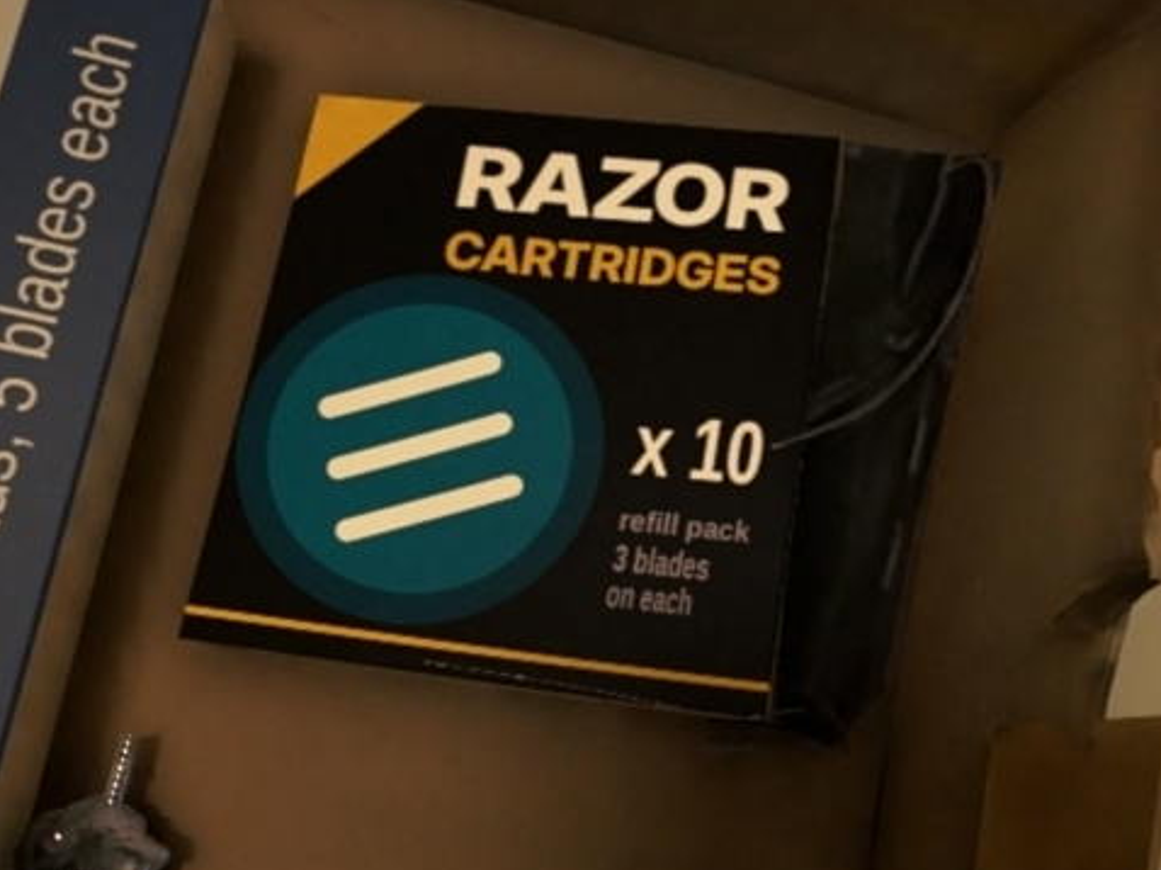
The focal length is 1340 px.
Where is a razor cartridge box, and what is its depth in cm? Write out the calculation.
Position in the image: (666, 385)
Opposite edges: (260, 327), (927, 470)
Size in pixels = √((927 − 260)² + (470 − 327)²) = 682 px
Actual size ≈ 11.1 cm
Distance = focal length × actual size ÷ size in pixels = 1340 × 11.1 ÷ 682 = 21.8 cm
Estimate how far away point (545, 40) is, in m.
0.252
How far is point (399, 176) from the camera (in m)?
0.225
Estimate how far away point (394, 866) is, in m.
0.223
